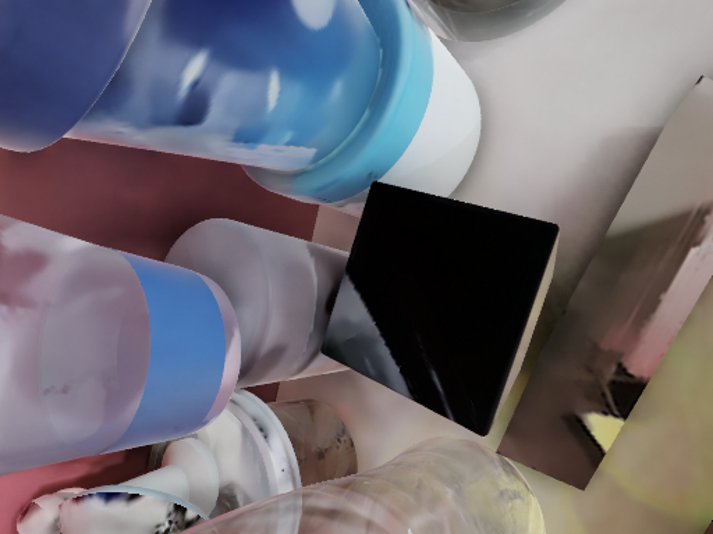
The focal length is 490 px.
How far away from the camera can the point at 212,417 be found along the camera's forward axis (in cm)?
16.4

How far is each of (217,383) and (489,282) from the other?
91 mm

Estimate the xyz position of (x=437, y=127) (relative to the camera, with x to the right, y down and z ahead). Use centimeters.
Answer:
(3.1, -5.4, 18.7)

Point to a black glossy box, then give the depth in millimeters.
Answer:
[415, 299], 157 millimeters

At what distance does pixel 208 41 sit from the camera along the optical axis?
10.7cm

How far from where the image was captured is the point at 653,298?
0.574ft

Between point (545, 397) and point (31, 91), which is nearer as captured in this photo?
point (31, 91)

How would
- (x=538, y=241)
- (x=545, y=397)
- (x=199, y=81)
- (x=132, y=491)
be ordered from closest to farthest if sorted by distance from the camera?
(x=199, y=81) → (x=538, y=241) → (x=132, y=491) → (x=545, y=397)

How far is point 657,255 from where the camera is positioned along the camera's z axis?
17.4cm

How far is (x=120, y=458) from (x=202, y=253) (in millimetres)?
104

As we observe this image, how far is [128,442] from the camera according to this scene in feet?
0.471

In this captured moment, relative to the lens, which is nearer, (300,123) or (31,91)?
(31,91)

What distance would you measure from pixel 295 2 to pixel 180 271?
91 mm

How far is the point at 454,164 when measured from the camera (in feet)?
0.690

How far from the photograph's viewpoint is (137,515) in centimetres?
16.1

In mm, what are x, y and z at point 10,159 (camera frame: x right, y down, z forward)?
(-113, -35, 159)

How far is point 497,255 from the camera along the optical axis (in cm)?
14.4

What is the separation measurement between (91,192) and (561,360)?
188mm
